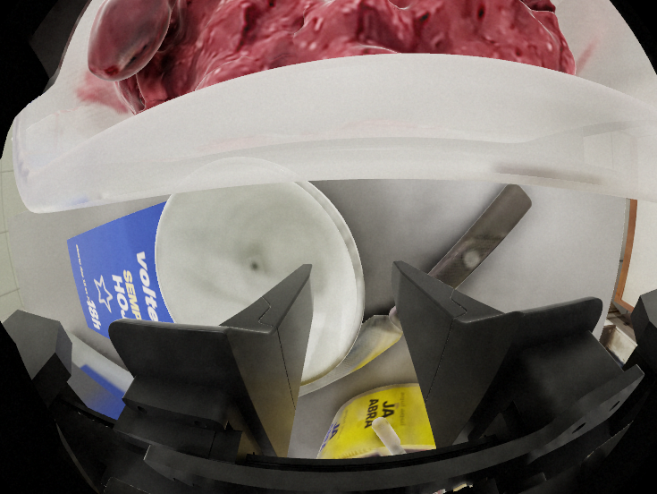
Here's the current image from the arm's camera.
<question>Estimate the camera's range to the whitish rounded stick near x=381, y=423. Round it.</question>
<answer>About 11 centimetres.</answer>
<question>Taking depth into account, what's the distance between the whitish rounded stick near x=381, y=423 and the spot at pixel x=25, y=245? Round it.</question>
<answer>About 82 centimetres.</answer>
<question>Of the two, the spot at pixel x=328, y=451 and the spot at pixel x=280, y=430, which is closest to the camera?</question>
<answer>The spot at pixel x=280, y=430.</answer>
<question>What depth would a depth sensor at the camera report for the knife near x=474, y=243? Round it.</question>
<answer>About 12 centimetres.</answer>
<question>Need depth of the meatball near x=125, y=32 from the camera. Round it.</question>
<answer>About 7 centimetres.</answer>
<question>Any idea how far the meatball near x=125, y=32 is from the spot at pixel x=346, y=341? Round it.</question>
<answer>About 17 centimetres.</answer>
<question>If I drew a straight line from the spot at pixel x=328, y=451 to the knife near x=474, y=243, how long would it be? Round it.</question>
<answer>About 15 centimetres.</answer>
